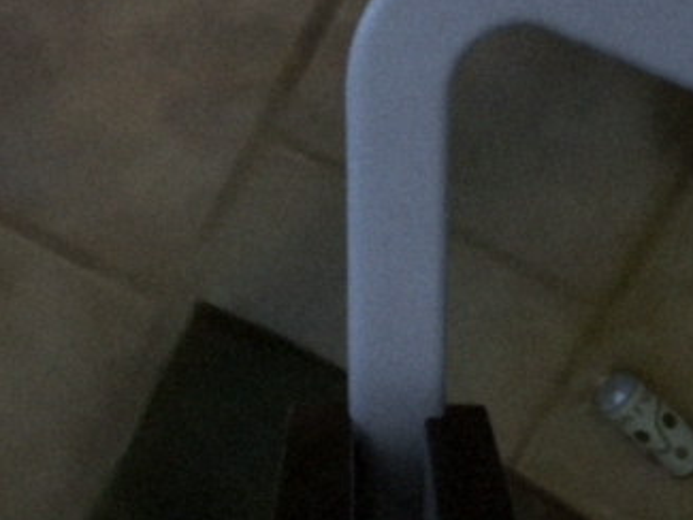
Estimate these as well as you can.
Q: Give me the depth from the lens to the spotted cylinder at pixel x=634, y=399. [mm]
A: The spotted cylinder at pixel x=634, y=399 has a depth from the camera of 947 mm.
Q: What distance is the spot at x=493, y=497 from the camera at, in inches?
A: The camera is separated from the spot at x=493, y=497 by 4.4 in.
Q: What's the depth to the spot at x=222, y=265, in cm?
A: Relative to the camera, the spot at x=222, y=265 sits at a depth of 96.0 cm.
